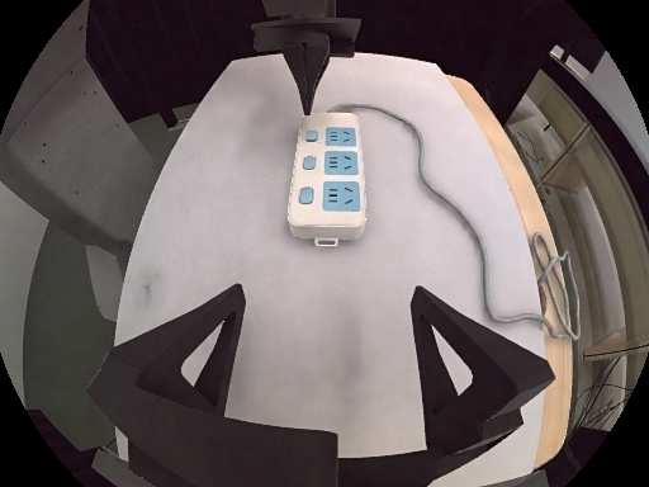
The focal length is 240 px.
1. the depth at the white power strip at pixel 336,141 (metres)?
0.244
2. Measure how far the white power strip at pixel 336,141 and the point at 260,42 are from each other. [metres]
0.135
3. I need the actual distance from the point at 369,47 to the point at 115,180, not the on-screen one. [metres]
1.486
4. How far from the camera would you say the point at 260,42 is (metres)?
0.158
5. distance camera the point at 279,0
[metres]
0.096
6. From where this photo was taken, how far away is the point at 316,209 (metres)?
0.208
